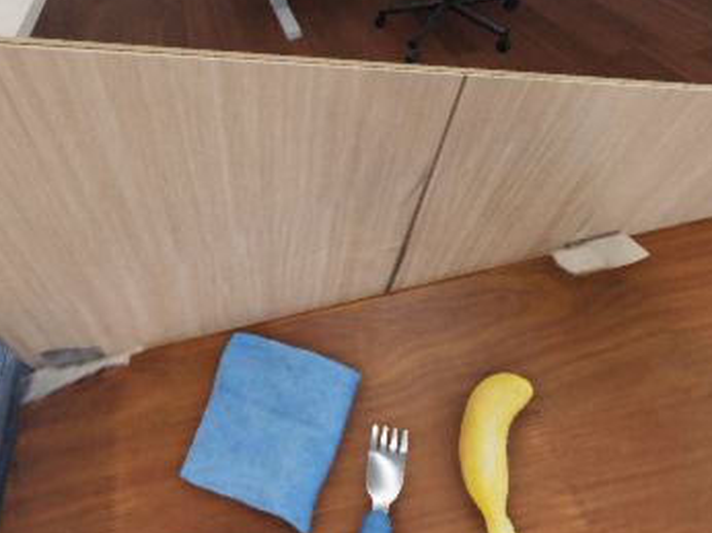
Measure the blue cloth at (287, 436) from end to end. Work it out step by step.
Physical span ≈ 10.5 cm
Edges: (206, 407), (335, 453)
Apparent span = sqrt((335 - 206)^2 + (453 - 407)^2) = 137 px
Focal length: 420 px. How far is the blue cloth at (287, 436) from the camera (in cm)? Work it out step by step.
Depth = focal length * physical span / apparent span = 420 * 10.5 / 137 = 32.2 cm
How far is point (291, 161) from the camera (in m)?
0.252
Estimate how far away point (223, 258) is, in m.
0.308
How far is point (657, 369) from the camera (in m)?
0.306
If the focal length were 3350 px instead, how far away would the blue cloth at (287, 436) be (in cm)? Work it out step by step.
Depth = focal length * physical span / apparent span = 3350 * 10.5 / 137 = 256.8 cm
